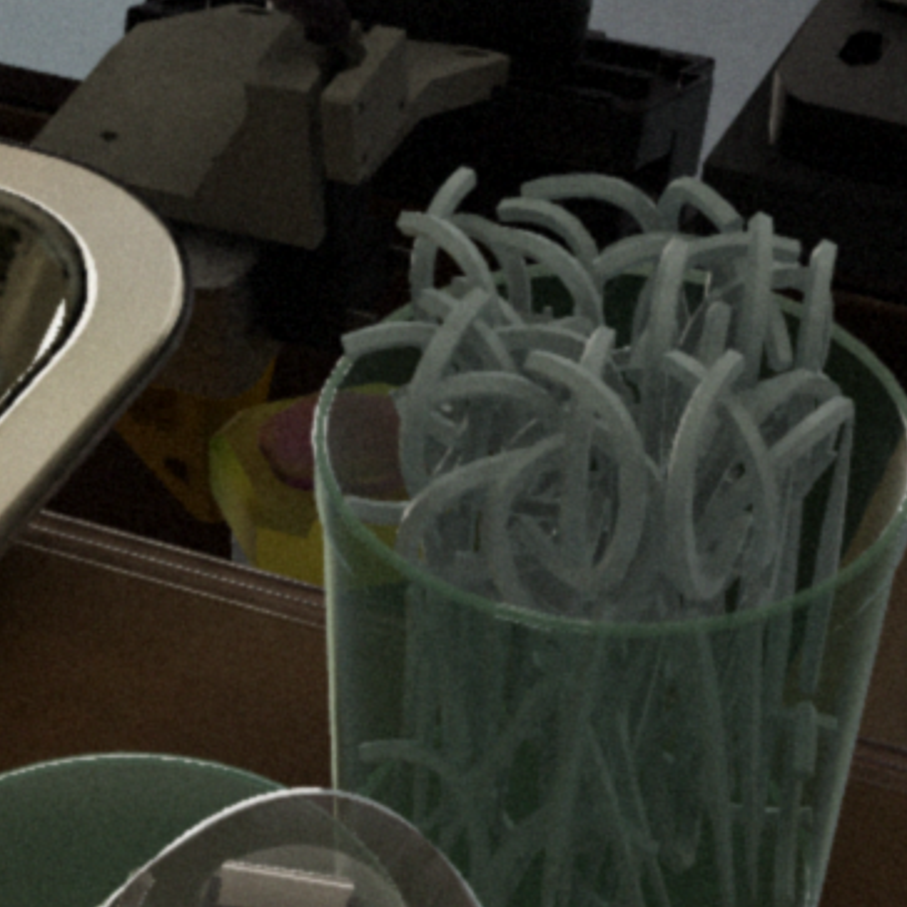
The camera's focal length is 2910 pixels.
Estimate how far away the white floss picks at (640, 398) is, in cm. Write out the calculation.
Physical span ≈ 4.2 cm
Edges: (398, 388), (854, 408)
Span in the image = √((854 − 398)² + (408 − 388)²) = 456 px
Distance from the camera = focal length × physical span / span in the image = 2910 × 4.2 / 456 = 26.8 cm
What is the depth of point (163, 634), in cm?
36.5
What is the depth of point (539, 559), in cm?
27.7
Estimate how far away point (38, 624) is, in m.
0.368
